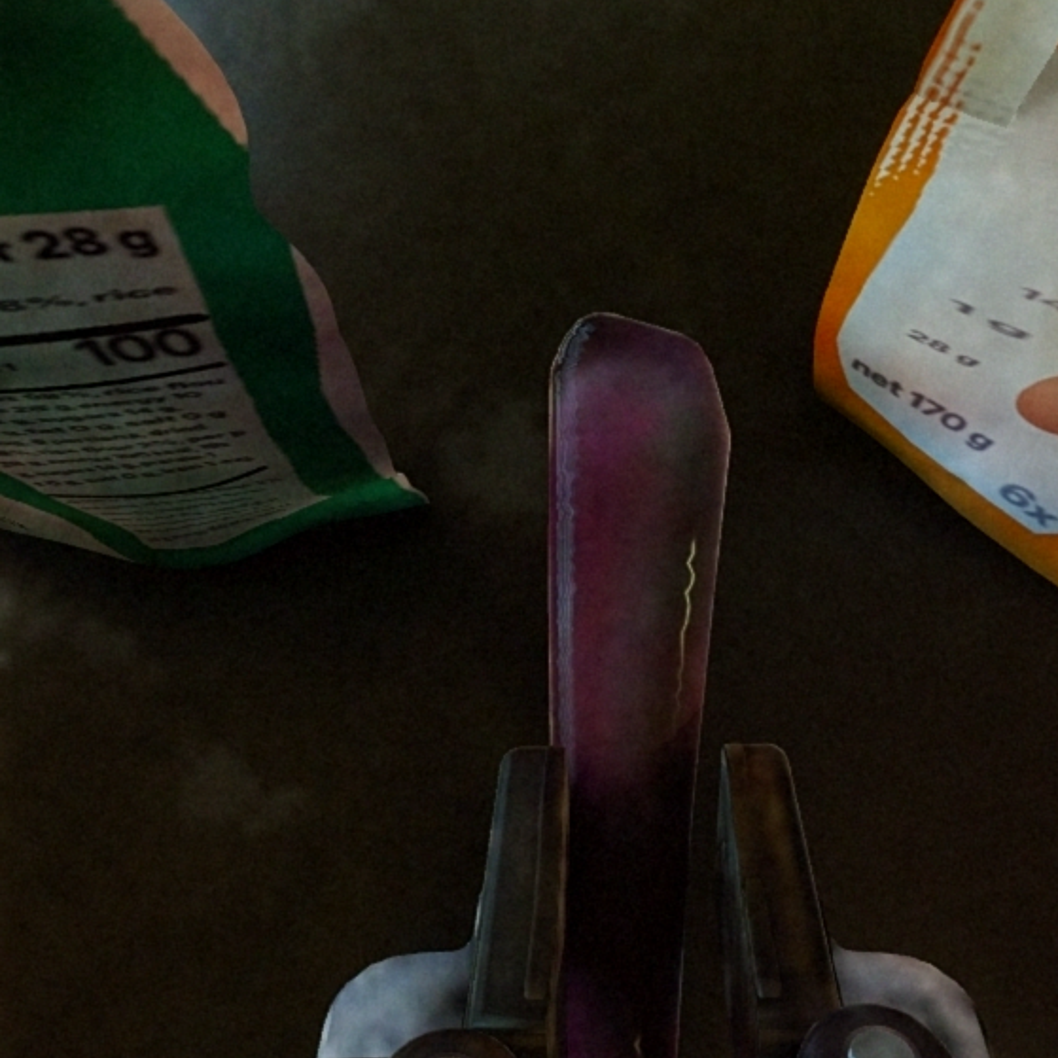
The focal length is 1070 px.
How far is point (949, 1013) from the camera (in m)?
0.089
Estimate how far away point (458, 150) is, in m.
0.271
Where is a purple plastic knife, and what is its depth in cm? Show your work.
Location: (653, 409)
Endpoints: (548, 686), (703, 686)
Size in the image = 703 - 548 = 155 px
Real size ≈ 1.9 cm
Depth = focal length · real size / size in the image = 1070 · 1.9 / 155 = 13.1 cm
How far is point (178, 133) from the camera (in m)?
0.090
